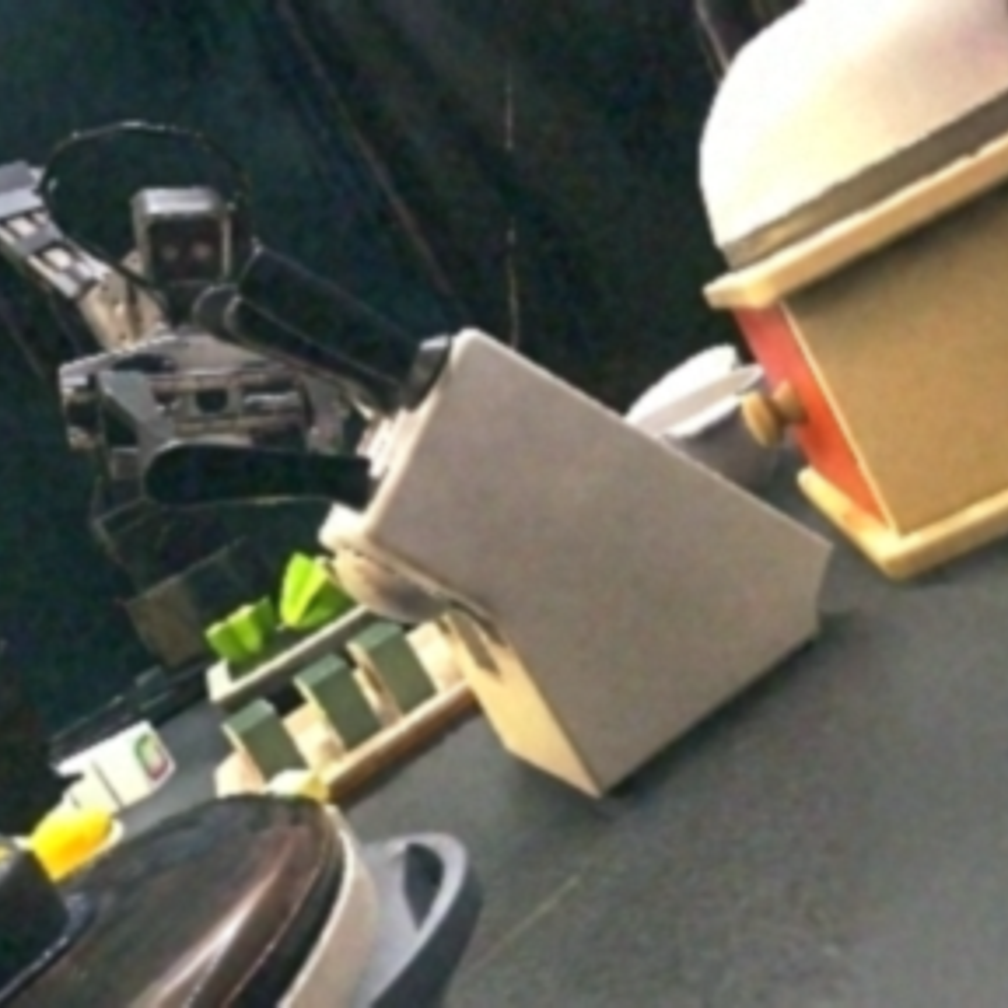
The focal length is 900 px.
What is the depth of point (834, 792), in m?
0.209
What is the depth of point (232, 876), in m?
0.146
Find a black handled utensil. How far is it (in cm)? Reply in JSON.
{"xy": [344, 327], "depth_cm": 23.3}
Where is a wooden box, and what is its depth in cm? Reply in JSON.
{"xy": [999, 379], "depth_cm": 27.9}
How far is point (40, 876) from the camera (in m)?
0.153
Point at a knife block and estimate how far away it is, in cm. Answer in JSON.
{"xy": [628, 666], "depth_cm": 25.3}
